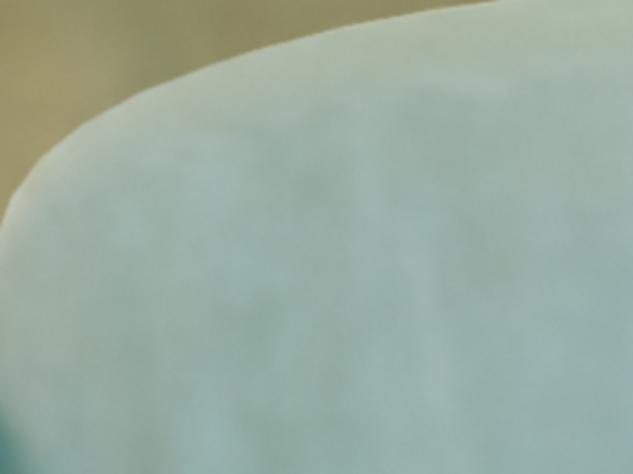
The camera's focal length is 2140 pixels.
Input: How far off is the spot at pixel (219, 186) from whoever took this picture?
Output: about 3.5 in
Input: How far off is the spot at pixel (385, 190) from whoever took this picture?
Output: about 3.3 in
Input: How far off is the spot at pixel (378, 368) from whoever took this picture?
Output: about 3.3 in
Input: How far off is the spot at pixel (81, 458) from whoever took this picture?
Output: about 3.8 in
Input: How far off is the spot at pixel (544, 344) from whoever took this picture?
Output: about 3.2 in
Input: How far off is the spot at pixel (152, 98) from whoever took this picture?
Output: about 3.8 in
